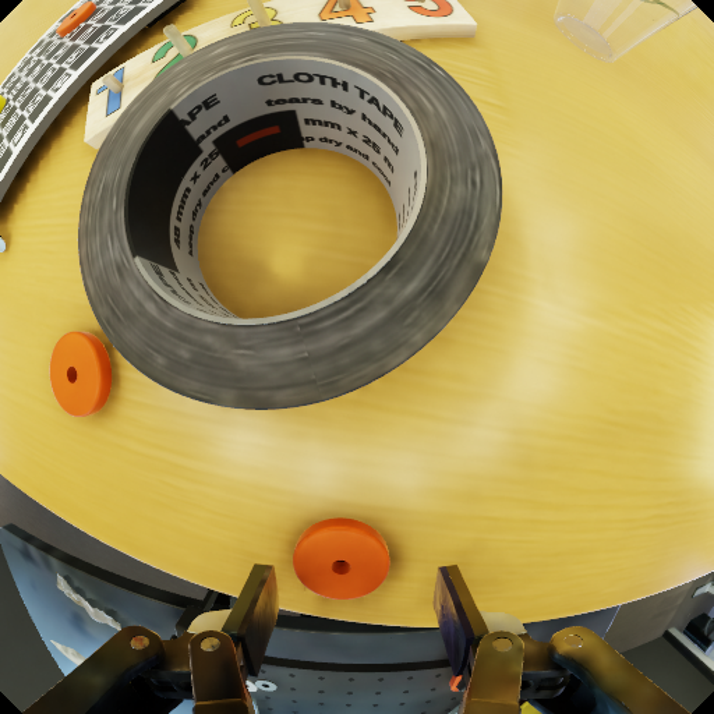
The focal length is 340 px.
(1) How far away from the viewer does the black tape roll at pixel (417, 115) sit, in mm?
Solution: Its depth is about 70 mm.
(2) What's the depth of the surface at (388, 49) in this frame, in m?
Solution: That's 0.069 m.
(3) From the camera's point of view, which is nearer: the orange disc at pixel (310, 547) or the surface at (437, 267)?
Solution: The surface at (437, 267) is closer.
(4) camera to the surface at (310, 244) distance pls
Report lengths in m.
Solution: About 0.119 m.
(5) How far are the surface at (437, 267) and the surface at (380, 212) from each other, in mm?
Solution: 59 mm or so.
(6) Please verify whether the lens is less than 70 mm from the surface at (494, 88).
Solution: No.
